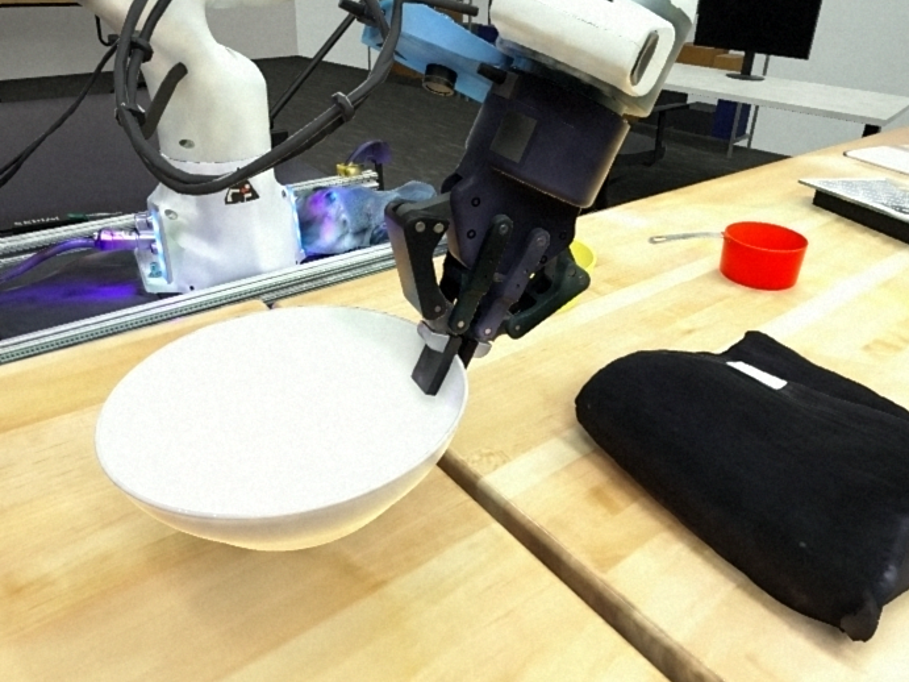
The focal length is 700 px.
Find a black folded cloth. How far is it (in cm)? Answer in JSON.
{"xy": [782, 482], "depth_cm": 40.8}
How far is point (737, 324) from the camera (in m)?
0.676
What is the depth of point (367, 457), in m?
0.394
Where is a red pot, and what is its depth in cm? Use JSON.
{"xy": [762, 263], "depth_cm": 73.4}
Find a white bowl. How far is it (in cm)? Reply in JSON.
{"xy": [274, 396], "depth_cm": 41.3}
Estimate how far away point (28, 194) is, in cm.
104.0
